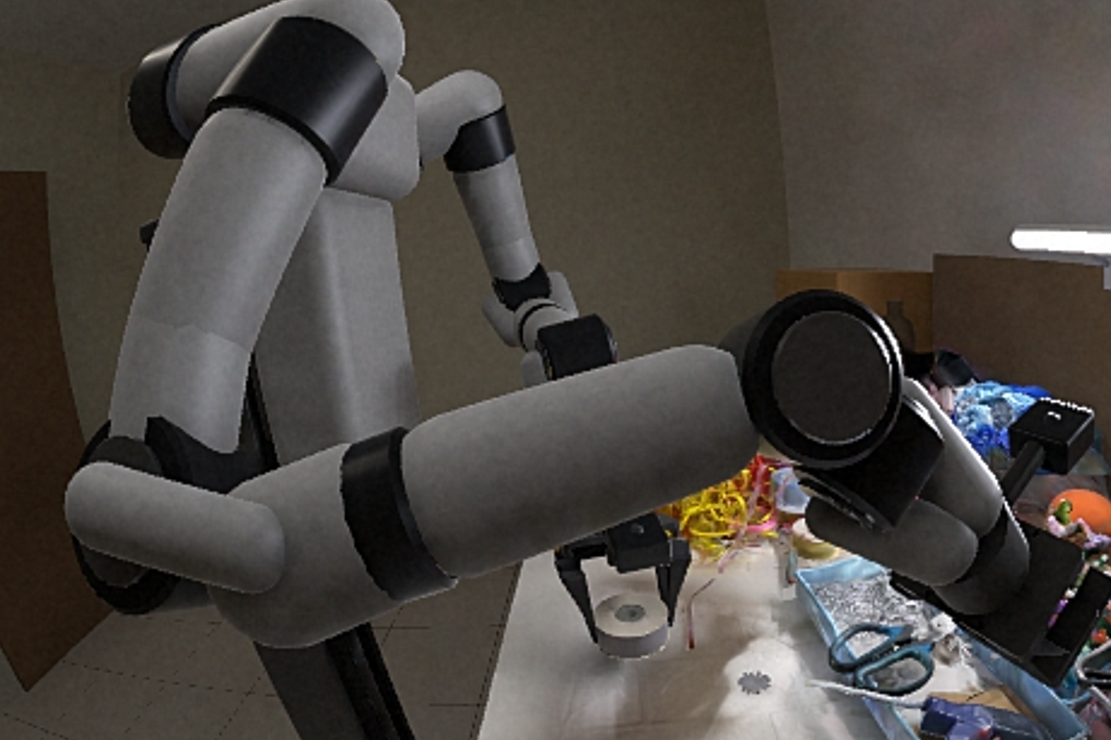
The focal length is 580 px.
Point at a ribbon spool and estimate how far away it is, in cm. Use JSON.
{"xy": [635, 630], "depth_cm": 48.5}
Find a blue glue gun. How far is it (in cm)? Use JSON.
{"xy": [1035, 738], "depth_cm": 32.0}
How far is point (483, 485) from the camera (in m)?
0.18
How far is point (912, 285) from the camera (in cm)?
104.2
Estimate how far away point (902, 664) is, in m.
0.47
